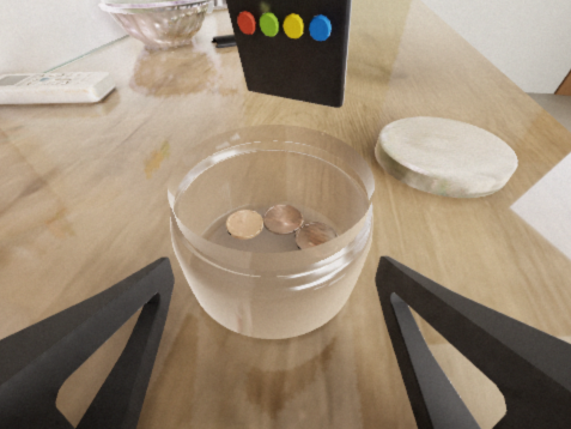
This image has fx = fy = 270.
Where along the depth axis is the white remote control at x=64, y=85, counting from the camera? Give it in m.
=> 0.275 meters
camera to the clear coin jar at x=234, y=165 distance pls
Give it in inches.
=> 5.8 inches
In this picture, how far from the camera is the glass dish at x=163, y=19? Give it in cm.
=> 39.2 centimeters
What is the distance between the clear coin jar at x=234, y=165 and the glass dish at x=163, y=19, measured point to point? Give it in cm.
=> 39.2 centimeters
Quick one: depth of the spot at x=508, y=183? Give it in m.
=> 0.196 meters
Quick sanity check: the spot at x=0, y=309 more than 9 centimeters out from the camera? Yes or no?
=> Yes
